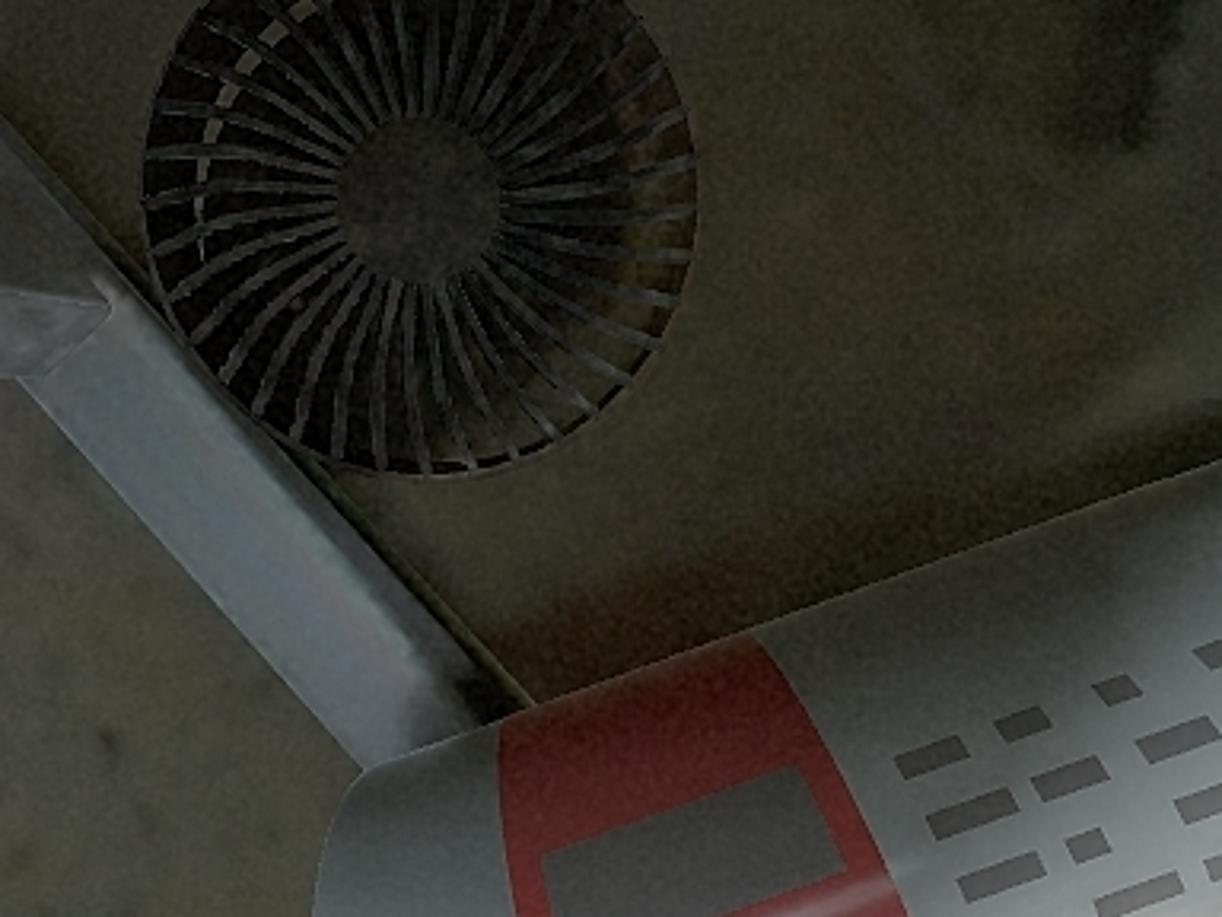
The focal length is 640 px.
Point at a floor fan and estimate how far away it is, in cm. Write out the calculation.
Pixel: (529, 281)
Endpoints: (136, 191), (706, 191)
Apparent size = 706 - 136 = 570 px
Physical size ≈ 20.9 cm
Depth = focal length · physical size / apparent size = 640 · 20.9 / 570 = 23.5 cm
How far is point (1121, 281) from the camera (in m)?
0.29
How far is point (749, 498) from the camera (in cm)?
30.2
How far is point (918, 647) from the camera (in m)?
0.19
